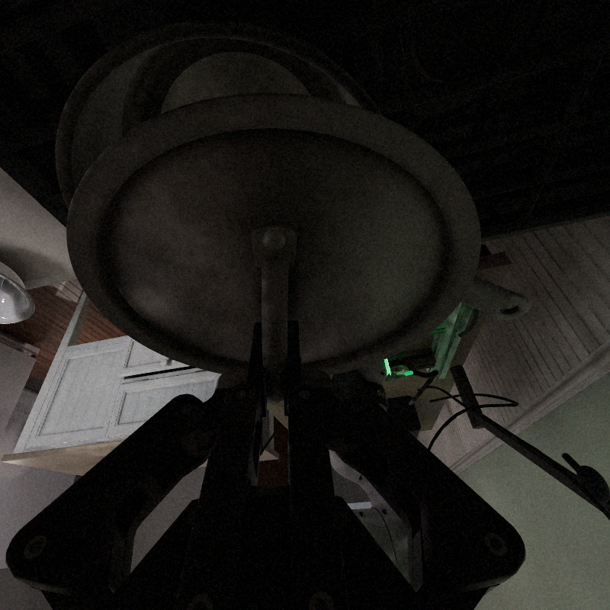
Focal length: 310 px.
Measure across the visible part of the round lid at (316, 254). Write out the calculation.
Real span ≈ 17.7 cm
Endpoints: (94, 161), (452, 311)
Apparent span = √((452 − 94)² + (311 − 161)²) = 388 px
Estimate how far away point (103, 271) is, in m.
0.153
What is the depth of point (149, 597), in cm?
7.1
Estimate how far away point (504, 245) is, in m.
1.040
